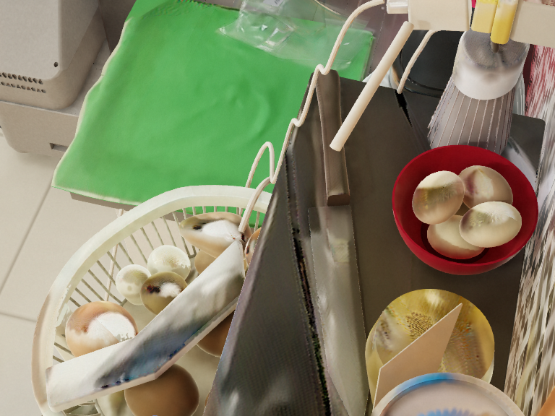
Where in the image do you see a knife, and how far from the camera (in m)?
(349, 374), 0.798 m

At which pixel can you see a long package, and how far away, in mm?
(103, 372), 889 mm

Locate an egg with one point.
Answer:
(443, 204)

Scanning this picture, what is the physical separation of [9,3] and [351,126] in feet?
4.900

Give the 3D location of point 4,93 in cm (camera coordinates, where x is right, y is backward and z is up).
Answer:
(-61.5, -210.7, 25.8)

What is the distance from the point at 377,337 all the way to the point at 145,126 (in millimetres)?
657

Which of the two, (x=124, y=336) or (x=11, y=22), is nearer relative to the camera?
(x=124, y=336)

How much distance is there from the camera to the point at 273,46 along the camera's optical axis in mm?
1338

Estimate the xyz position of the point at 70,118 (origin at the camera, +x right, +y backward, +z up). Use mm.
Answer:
(-468, -2113, 204)

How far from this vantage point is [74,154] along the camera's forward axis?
4.034 feet

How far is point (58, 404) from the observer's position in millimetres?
873

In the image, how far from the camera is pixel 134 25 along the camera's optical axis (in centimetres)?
135.5

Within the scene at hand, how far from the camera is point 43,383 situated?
2.981 feet

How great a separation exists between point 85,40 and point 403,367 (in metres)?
1.633

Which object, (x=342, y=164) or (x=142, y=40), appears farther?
(x=142, y=40)

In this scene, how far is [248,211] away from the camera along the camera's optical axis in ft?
3.207

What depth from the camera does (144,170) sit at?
121.6 cm

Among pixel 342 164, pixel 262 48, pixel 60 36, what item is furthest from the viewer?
pixel 60 36

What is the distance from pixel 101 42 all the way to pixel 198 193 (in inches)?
50.42

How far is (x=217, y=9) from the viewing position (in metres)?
1.380
